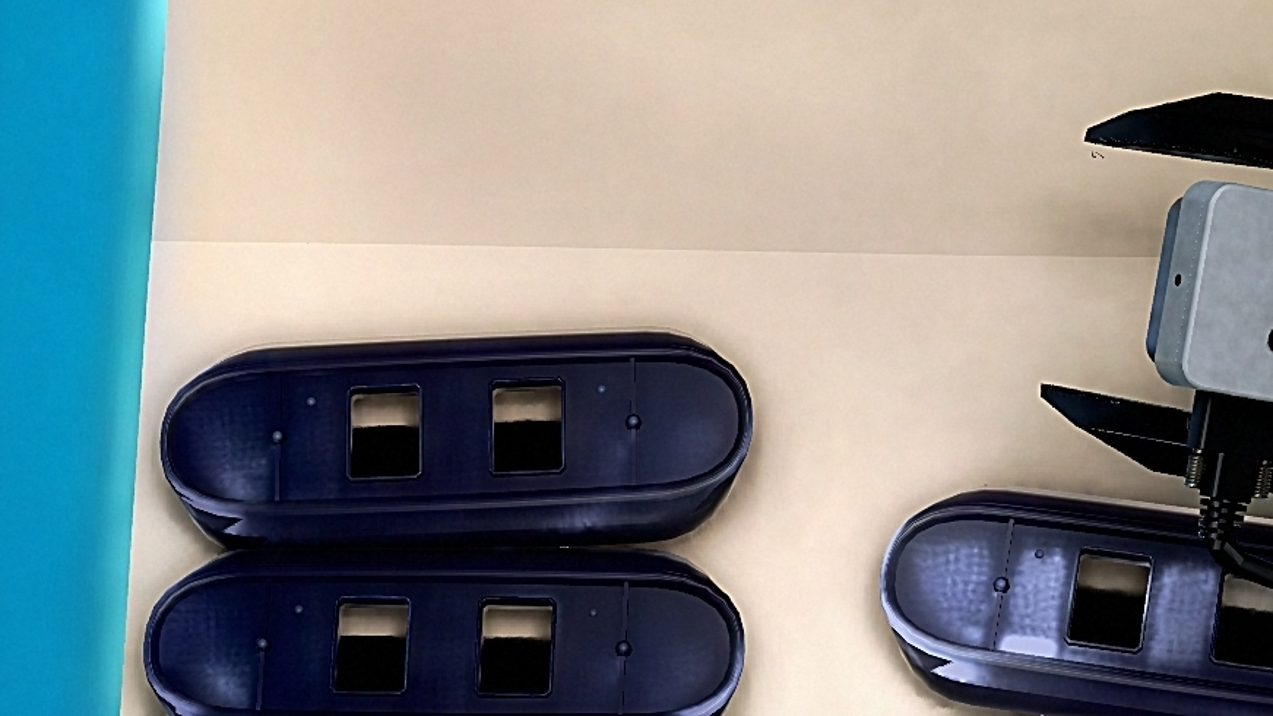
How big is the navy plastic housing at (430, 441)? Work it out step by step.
Physical size ≈ 15.6 cm
Edge pixels: (161, 452), (752, 430)
Apparent size = √((752 − 161)² + (452 − 430)²) = 591 px
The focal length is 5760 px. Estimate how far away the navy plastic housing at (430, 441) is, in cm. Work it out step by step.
Depth = focal length × physical size ÷ apparent size = 5760 × 15.6 ÷ 591 = 152.0 cm
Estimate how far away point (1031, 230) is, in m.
1.544
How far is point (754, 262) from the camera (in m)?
1.546
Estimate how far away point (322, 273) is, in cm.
155.4
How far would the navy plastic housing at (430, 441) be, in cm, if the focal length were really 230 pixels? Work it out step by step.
Depth = focal length × physical size ÷ apparent size = 230 × 15.6 ÷ 591 = 6.1 cm
